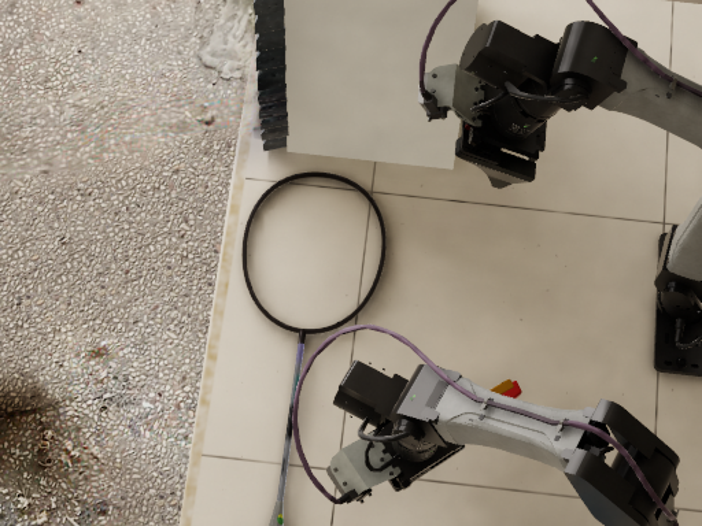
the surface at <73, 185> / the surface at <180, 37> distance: 0.3 m
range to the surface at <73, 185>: 2.7 m
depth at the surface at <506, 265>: 2.3 m
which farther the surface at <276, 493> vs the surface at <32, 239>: The surface at <32, 239>
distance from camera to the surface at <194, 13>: 2.8 m
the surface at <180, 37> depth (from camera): 2.8 m
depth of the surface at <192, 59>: 2.8 m
